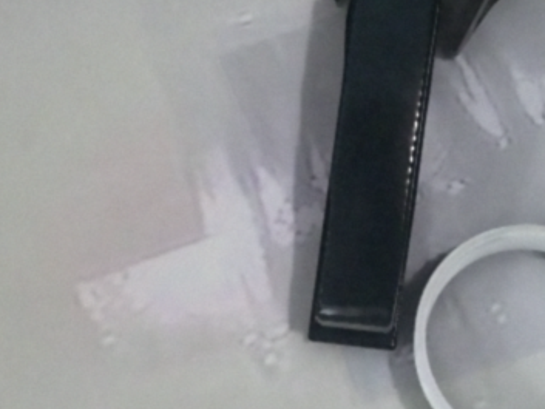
Judging by eye, the spot at column 60, row 381 is 59.6 centimetres from the camera.
The distance from the camera to the spot at column 530, row 235 comes out to 56.1 centimetres.
The actual distance between the spot at column 530, row 235 and the spot at column 236, row 323 is close to 13.2 centimetres.
The camera sees the spot at column 236, row 323 at a depth of 59.5 centimetres.
The image puts the spot at column 148, row 204 at a depth of 61.1 centimetres.
